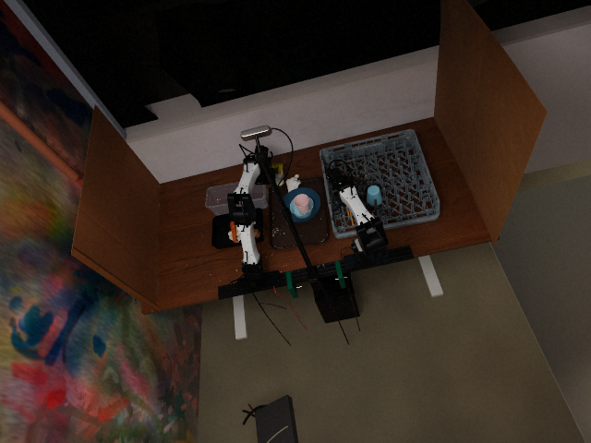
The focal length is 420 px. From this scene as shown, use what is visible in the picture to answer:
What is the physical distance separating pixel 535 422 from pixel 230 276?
5.486ft

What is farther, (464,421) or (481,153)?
(464,421)

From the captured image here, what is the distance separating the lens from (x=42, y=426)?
1.328 meters

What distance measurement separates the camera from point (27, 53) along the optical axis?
5.219ft

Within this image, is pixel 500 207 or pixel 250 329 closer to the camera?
pixel 500 207

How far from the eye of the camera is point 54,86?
171.7 centimetres

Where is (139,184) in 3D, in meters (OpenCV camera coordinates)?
(-0.807, -0.194, 2.169)

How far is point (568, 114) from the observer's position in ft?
7.845

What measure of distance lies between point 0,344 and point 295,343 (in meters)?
1.611

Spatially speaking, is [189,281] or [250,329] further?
[250,329]

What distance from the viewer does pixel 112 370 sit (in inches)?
68.15

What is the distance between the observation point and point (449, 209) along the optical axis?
1.945 metres

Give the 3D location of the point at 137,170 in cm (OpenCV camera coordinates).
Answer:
(-82.5, -26.7, 218.0)

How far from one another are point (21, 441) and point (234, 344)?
4.737ft

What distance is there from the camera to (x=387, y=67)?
2.009m

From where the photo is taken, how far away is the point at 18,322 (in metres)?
1.318

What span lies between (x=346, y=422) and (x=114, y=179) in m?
1.720
